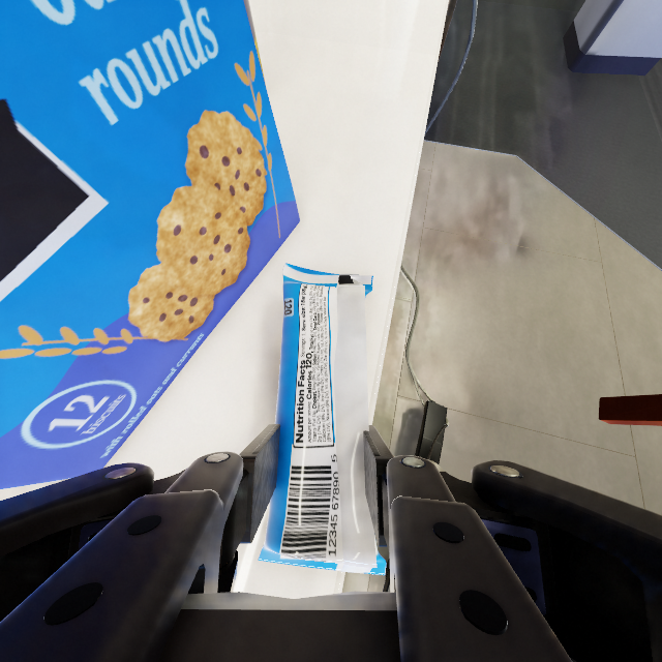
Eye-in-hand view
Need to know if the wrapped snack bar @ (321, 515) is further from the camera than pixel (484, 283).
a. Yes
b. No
b.
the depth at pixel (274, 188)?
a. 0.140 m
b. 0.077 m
a.
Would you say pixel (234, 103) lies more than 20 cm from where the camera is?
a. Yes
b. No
b.
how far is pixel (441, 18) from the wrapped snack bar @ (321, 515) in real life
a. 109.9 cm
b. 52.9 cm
b.
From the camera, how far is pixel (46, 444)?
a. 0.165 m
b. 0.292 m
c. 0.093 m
c.
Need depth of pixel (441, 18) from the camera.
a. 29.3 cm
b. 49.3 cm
a.
